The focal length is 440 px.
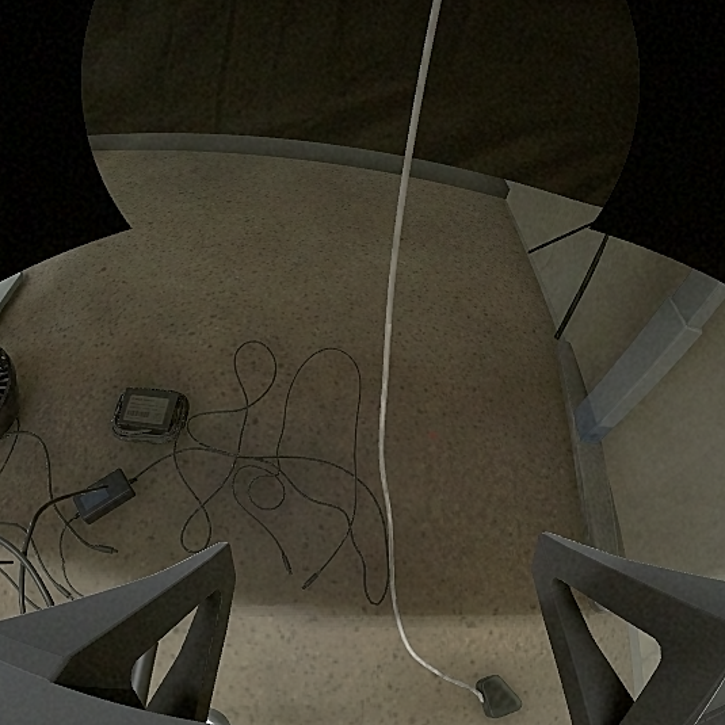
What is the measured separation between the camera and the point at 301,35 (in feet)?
1.975

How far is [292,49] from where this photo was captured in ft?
2.040

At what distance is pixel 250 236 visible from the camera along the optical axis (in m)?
1.153

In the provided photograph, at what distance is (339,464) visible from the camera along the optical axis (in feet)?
2.496

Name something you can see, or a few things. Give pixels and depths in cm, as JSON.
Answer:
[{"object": "power adapter", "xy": [137, 411], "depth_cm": 71.9}, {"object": "dark grey rounded block", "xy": [506, 705], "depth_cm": 49.7}]

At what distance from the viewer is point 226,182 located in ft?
4.402

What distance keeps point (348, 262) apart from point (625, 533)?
0.920 meters

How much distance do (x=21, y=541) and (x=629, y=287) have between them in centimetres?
127.5

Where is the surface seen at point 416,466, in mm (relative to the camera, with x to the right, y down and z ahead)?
(99, 190, 783)

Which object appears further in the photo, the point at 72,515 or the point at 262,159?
the point at 262,159

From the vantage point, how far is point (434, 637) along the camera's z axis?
22.99 inches

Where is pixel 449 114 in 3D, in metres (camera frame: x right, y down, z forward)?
(0.159, -0.457, 0.712)

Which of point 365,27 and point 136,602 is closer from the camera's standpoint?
point 136,602

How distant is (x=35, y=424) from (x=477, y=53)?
1.055 meters

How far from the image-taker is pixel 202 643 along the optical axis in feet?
0.297

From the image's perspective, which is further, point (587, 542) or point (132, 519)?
point (587, 542)

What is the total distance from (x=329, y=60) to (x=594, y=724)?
2.763 feet

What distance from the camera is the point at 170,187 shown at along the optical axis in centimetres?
128.1
